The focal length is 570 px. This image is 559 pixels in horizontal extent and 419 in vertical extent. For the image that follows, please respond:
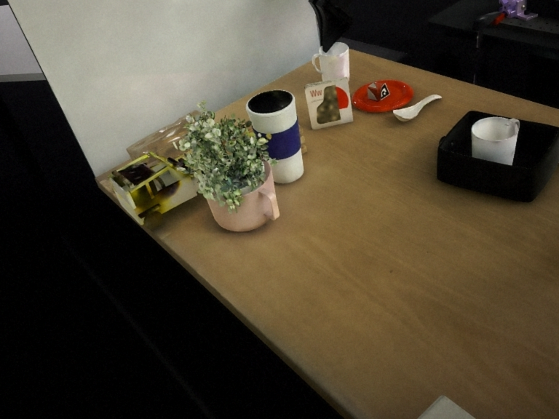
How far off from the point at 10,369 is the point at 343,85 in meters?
1.401

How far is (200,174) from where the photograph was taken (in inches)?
35.13

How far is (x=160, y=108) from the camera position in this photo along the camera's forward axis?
1.405 metres

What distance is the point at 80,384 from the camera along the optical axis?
1.708m

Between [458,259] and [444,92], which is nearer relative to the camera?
[458,259]

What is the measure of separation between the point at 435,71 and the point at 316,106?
60.7 centimetres

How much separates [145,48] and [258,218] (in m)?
0.582

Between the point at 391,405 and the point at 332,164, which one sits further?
the point at 332,164

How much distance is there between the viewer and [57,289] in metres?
2.064

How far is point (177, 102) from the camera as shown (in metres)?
1.427

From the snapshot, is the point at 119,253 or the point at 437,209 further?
the point at 119,253

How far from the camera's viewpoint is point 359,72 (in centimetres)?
139.0

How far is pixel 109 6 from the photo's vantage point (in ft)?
4.035

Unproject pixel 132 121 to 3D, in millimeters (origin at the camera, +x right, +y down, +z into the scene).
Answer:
(-356, -212, 1374)

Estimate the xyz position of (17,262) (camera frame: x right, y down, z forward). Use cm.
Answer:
(-102.8, 20.7, 223.8)

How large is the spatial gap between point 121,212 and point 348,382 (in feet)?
5.920

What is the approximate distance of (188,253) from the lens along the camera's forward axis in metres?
0.990
